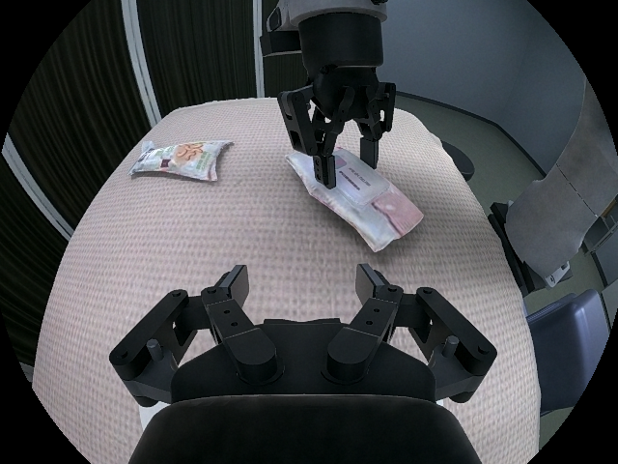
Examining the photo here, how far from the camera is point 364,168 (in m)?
0.242

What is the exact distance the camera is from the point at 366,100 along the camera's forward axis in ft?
0.583

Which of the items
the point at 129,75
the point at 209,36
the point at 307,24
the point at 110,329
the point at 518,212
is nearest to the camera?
the point at 307,24

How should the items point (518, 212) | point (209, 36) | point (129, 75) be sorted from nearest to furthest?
point (518, 212)
point (129, 75)
point (209, 36)

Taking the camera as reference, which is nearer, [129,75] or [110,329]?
[110,329]

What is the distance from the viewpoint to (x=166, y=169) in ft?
0.949

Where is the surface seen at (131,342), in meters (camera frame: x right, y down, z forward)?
(-0.065, 0.041, 0.054)

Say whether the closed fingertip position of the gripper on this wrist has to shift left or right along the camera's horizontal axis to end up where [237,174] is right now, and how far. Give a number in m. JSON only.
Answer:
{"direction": "left", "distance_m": 0.102}

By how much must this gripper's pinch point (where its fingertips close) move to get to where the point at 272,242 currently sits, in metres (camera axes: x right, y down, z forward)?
(-0.035, -0.020, 0.088)

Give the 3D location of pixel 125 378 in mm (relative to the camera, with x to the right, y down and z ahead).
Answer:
(-62, 50, 43)

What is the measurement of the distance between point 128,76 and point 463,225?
0.996 metres

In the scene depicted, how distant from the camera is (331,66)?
0.146 meters

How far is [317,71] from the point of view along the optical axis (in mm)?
147

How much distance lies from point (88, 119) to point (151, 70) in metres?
0.277

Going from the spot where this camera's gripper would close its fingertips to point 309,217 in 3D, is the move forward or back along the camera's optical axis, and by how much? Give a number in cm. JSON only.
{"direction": "forward", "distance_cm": 11.1}

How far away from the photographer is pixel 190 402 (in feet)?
0.075

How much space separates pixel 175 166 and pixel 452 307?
0.370 m

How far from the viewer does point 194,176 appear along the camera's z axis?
0.943 ft

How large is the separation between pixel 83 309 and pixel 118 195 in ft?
0.677

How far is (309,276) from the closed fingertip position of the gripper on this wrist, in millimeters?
66

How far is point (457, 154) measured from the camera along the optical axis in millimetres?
761

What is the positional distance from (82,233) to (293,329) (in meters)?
0.403

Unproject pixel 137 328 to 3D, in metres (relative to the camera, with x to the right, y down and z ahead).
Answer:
(-0.069, 0.039, 0.063)

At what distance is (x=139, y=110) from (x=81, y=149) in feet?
0.844

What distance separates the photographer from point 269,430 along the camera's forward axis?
0.058 feet

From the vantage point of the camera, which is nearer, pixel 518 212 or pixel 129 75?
pixel 518 212
